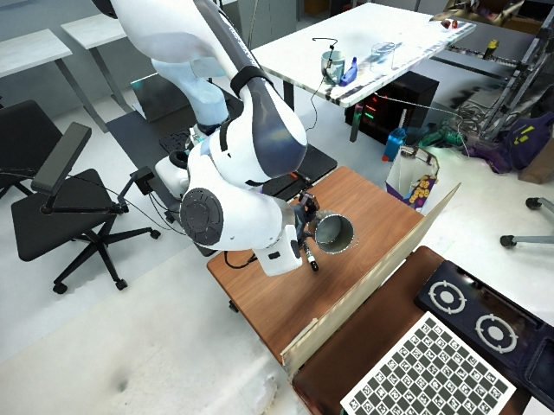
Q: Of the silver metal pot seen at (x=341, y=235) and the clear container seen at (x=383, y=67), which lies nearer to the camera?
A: The silver metal pot
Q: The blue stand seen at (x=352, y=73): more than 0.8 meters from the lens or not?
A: Yes
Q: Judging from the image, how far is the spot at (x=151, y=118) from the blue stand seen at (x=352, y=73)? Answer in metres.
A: 0.97 meters
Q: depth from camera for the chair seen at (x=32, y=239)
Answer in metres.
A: 1.29 meters
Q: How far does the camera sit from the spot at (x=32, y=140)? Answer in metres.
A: 1.35 meters
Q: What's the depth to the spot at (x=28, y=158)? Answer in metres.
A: 1.38 meters
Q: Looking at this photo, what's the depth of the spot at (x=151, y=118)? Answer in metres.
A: 1.30 meters
